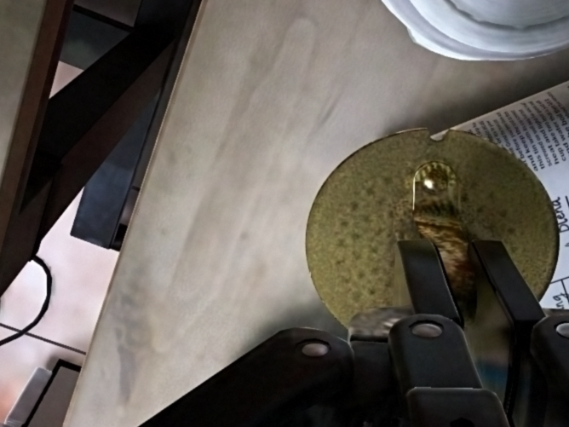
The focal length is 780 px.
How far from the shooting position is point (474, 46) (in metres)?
0.232

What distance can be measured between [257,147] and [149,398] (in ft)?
0.455

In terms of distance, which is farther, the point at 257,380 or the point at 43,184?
the point at 43,184

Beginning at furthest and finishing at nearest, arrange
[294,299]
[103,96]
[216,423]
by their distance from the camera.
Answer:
[103,96]
[294,299]
[216,423]

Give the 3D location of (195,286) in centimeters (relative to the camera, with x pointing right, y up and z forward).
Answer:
(-4.0, -3.3, 34.8)

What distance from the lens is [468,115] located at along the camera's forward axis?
0.310 m

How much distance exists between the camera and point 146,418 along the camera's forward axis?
38.0 centimetres

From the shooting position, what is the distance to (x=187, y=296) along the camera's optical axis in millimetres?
351

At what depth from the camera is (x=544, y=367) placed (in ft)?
0.387

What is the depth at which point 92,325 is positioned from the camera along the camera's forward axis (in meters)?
1.430

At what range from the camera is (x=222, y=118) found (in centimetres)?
31.6

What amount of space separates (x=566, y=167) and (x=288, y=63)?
4.42 inches

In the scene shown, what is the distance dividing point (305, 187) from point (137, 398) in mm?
136

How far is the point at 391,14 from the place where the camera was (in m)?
0.296

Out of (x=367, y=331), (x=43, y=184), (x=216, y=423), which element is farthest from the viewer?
(x=43, y=184)

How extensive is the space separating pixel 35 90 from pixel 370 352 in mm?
306

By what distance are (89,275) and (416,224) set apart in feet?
4.174

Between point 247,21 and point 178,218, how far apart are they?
0.089 m

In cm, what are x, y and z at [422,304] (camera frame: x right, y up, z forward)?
(2.4, -1.6, 13.8)

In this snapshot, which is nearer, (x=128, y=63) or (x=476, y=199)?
(x=476, y=199)

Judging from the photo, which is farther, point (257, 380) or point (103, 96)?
point (103, 96)

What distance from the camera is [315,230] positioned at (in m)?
0.185

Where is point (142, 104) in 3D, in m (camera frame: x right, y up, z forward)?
(-0.188, 0.145, 1.042)
